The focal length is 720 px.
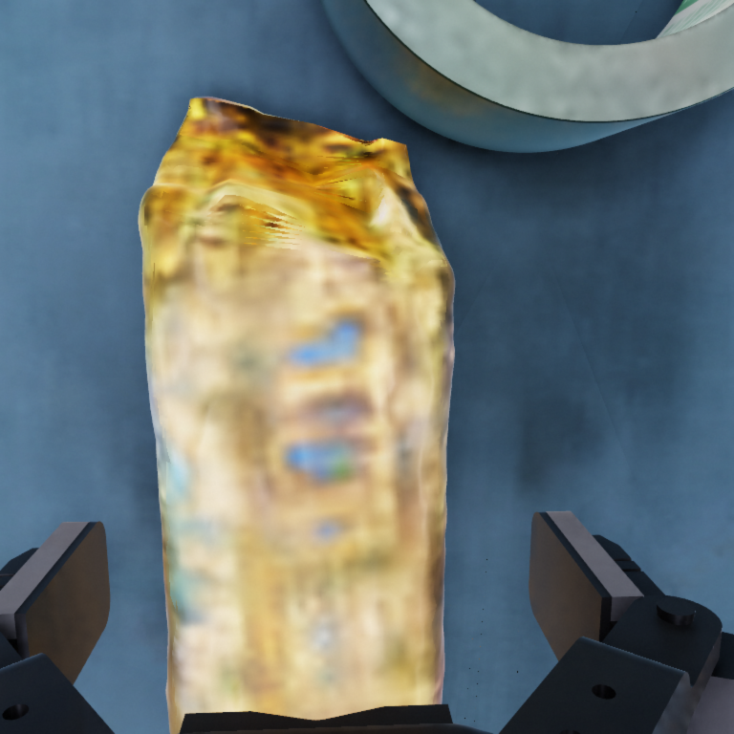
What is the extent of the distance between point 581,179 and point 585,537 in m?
0.082

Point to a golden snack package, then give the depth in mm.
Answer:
(350, 605), 129 mm

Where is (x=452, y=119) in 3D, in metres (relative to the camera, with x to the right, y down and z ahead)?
(0.017, -0.048, 0.141)

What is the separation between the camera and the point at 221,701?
13.1 centimetres

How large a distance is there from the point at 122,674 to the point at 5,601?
85 mm

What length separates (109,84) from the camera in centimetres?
15.5

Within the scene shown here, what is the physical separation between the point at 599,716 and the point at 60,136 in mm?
150

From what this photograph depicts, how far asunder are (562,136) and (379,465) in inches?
2.76

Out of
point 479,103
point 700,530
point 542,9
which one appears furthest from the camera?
point 700,530

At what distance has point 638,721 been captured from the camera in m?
0.072

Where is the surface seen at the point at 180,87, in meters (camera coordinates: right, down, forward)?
(-0.041, -0.061, 0.156)

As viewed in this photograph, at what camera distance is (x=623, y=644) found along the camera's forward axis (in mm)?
94

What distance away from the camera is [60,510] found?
0.564 feet

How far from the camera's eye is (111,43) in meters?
0.154

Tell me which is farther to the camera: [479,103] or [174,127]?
[174,127]

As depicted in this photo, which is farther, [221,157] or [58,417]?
[58,417]

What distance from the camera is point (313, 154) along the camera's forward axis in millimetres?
145

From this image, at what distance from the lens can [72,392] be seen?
0.547 ft
